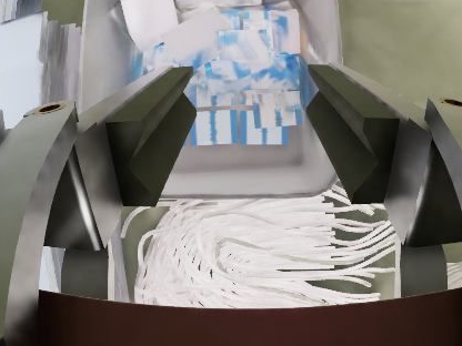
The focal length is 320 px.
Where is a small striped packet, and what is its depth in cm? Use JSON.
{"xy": [265, 108], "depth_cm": 20.3}
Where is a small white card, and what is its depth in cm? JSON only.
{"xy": [141, 11], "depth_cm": 17.9}
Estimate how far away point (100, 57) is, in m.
0.16
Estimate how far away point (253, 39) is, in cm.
19.3
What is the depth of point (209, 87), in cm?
20.0
